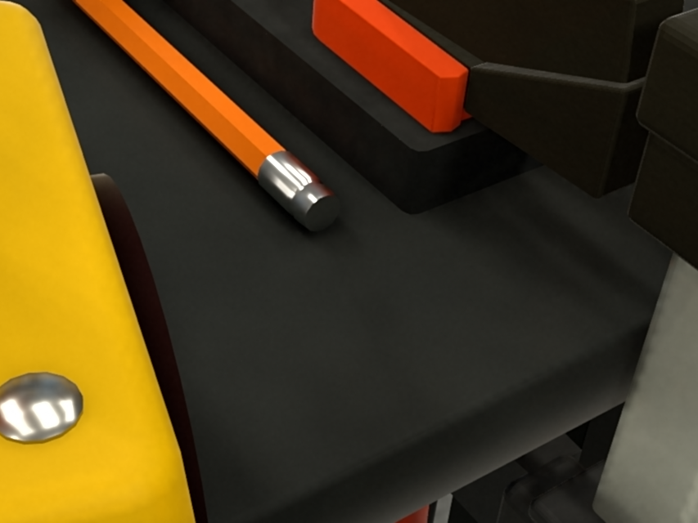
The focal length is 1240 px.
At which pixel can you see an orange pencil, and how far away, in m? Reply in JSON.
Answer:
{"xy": [180, 83], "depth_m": 0.217}

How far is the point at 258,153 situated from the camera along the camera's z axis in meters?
0.202

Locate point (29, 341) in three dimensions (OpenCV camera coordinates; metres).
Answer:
(-0.024, 0.006, 0.094)

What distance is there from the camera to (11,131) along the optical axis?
115 millimetres

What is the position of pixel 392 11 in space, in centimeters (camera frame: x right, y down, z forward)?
(0.7, -4.2, 21.0)

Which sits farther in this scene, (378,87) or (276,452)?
(378,87)

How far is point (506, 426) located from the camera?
17.9cm

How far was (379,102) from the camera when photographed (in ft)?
0.672

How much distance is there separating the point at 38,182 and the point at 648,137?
9.3 cm

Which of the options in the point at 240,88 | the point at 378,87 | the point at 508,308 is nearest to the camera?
the point at 508,308

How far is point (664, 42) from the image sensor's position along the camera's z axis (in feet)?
0.527

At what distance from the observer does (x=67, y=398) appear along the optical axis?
0.292 ft

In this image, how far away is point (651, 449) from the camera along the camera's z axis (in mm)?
193

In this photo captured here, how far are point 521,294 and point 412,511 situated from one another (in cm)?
3.7

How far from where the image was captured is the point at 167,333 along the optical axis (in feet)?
0.363

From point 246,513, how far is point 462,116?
0.259 ft

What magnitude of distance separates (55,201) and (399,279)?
89 mm

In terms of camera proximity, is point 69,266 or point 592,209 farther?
point 592,209
